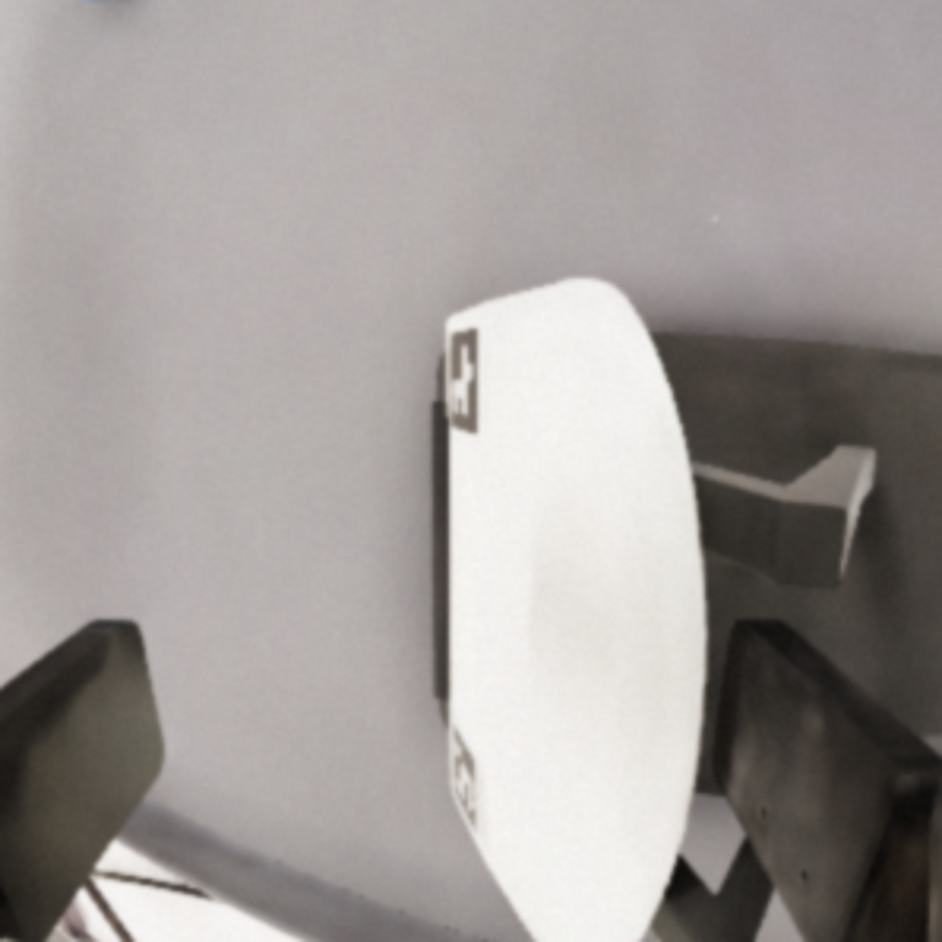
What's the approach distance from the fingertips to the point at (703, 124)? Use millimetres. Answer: 56 mm
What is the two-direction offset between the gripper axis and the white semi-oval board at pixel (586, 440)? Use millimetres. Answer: 20 mm right and 29 mm up
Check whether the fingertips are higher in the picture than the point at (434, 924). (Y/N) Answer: Y
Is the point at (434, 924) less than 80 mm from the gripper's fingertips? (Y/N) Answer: N
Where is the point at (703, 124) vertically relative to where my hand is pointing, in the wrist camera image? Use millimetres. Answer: 94 mm up
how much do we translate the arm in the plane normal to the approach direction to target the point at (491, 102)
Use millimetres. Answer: 10 mm right and 104 mm up
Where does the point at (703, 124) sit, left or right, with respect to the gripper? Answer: right
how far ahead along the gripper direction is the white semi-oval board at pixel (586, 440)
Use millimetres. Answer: 8 mm
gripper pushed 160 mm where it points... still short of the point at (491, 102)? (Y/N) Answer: N
